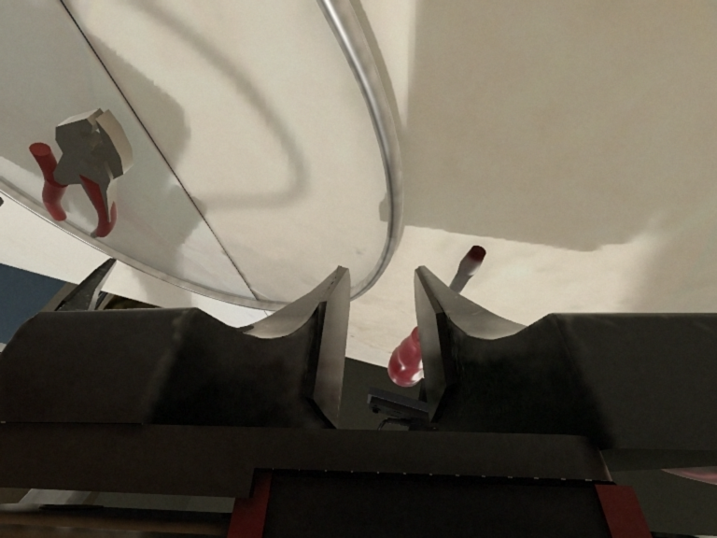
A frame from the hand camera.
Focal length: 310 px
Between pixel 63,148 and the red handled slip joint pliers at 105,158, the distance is 1.0 inches.
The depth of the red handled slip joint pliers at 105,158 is 6.8 inches.
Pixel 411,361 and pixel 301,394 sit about 7.9 inches from each other.
